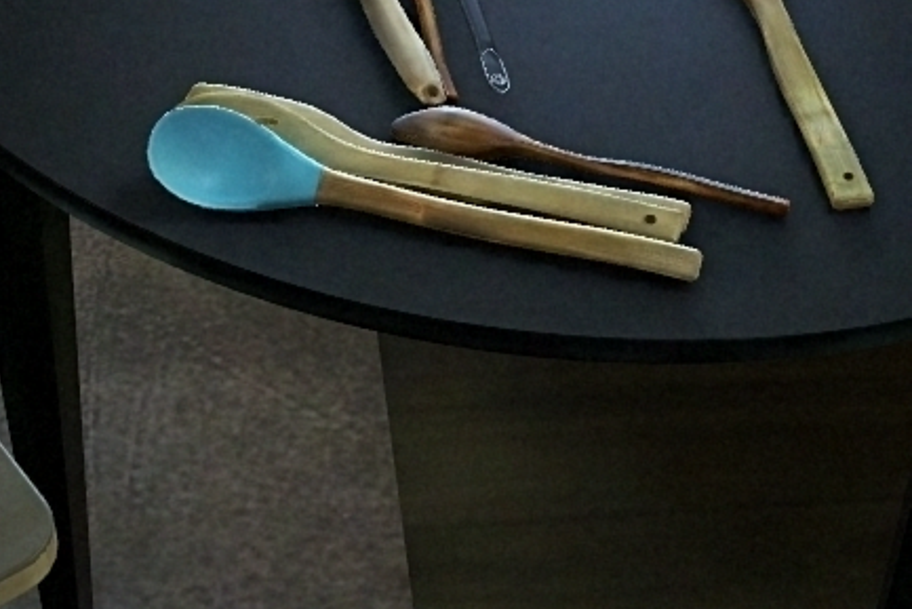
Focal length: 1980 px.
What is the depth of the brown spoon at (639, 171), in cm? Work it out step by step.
True size ≈ 22.6 cm
Opposite edges: (398, 118), (789, 205)
Apparent size = √((789 − 398)² + (205 − 118)²) = 401 px
Distance from the camera = focal length × true size ÷ apparent size = 1980 × 22.6 ÷ 401 = 111.6 cm
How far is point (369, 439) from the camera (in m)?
1.96
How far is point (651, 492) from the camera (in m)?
1.92
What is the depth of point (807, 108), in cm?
115.8
